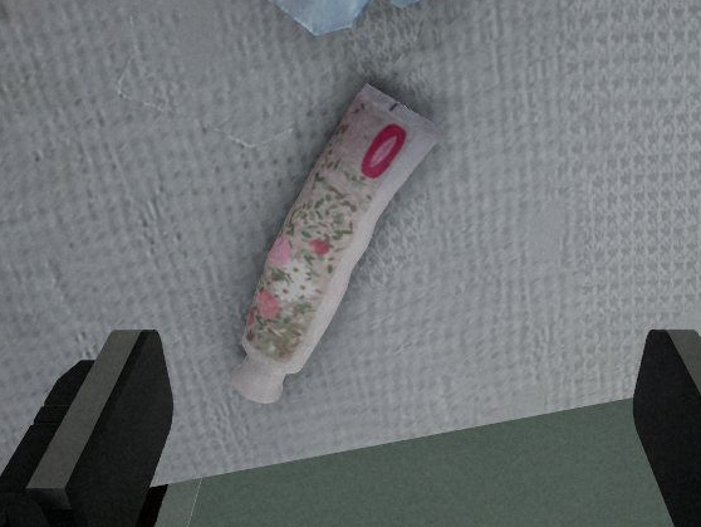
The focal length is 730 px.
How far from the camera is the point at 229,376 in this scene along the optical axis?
448 millimetres

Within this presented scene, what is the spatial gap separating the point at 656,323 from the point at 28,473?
38.9cm

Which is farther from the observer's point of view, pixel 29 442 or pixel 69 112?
pixel 69 112

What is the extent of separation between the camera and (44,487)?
0.10 m

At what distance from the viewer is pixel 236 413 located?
46.1cm

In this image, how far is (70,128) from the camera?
1.238 ft

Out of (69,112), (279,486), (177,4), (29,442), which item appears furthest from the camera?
(279,486)

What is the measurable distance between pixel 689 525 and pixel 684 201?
0.32 meters

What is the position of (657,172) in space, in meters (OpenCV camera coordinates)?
(0.162, -0.048, 0.378)

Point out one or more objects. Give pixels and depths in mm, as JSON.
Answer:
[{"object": "white tube", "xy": [343, 227], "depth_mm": 378}]

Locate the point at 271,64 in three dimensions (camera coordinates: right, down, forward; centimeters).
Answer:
(-3.8, -9.6, 35.9)

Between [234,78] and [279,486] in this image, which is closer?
[234,78]

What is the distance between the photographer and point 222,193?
1.284 ft

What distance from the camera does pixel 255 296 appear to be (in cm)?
40.2

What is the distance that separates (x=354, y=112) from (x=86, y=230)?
0.16 metres

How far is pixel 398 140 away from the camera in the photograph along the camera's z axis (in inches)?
14.00

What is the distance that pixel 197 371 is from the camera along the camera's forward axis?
0.45 meters

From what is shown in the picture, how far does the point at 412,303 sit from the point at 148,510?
523 mm
